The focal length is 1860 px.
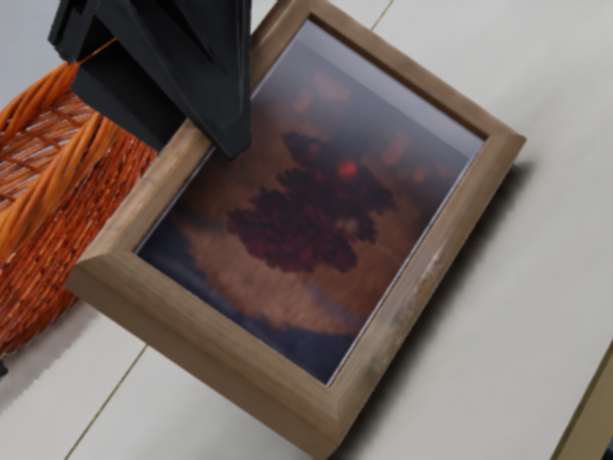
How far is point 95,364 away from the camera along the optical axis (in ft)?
3.383

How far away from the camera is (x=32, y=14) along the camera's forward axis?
1.502 m

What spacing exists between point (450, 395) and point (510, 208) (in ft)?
0.382

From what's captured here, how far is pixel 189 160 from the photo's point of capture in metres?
0.721

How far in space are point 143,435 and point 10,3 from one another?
2.246ft

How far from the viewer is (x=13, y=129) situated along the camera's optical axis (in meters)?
1.315

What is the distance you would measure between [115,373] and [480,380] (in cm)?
36.3

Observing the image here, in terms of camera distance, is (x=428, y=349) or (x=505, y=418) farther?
(x=428, y=349)

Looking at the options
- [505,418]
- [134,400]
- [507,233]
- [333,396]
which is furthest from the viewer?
[134,400]

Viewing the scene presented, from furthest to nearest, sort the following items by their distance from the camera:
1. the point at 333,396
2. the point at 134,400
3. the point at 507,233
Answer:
1. the point at 134,400
2. the point at 507,233
3. the point at 333,396

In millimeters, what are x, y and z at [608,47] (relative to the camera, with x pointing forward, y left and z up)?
(819, -134, 81)

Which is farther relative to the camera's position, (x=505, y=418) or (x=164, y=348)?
(x=164, y=348)

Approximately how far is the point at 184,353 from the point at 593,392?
168 millimetres

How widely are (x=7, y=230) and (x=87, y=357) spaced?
9.3 cm

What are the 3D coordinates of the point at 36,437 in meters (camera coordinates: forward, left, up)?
(1.010, 0.147, -0.113)

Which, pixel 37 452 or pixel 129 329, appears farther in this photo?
pixel 37 452

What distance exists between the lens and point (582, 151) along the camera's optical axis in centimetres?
75.5

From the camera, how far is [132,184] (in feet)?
3.798

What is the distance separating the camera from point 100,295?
2.304ft

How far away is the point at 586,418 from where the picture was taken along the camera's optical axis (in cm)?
60.6

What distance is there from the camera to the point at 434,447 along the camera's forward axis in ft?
2.150

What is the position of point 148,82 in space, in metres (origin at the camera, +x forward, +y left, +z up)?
(0.767, 0.065, 0.061)

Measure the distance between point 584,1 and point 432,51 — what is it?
13.6 cm
